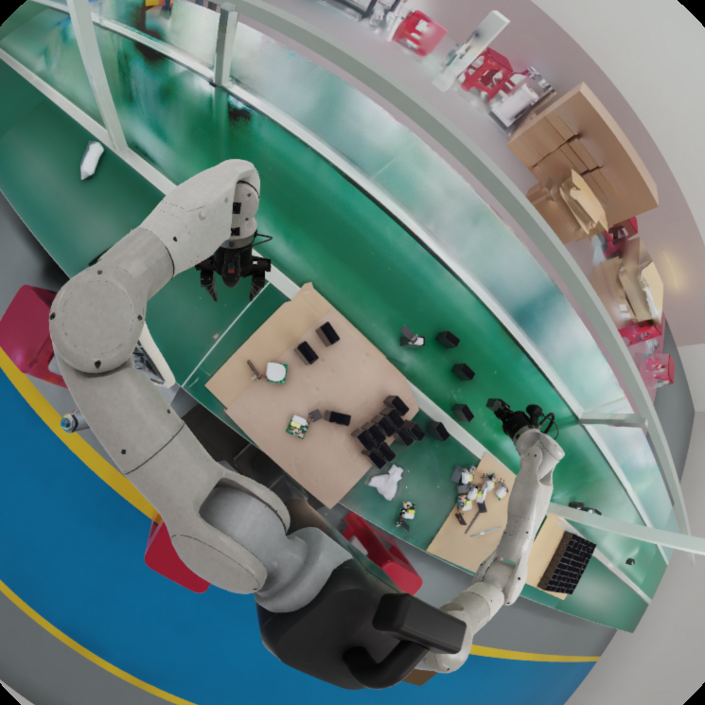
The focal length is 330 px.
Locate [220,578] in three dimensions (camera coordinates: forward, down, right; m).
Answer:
(0.285, 0.248, -0.145)

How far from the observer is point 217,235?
405 millimetres

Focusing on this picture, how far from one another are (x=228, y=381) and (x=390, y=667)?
2.259 feet

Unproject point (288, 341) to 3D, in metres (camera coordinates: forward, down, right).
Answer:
(0.832, -0.029, -0.163)

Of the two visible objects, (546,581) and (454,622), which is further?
(546,581)

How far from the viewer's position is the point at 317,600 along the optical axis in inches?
11.76

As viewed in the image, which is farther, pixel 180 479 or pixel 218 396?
pixel 218 396

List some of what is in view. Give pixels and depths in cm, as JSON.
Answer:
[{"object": "cardboard sheet", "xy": [267, 411], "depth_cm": 79.4}]

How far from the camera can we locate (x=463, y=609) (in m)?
0.455

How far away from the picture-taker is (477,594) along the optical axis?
0.507 m

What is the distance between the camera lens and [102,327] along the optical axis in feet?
0.802

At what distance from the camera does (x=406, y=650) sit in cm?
24.3

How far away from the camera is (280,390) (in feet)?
2.661

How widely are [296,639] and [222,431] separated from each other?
3.997 feet

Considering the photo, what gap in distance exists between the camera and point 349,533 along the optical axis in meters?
1.457

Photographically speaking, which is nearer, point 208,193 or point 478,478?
point 208,193

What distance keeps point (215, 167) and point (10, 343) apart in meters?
1.149

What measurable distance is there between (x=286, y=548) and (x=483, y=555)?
0.977 meters
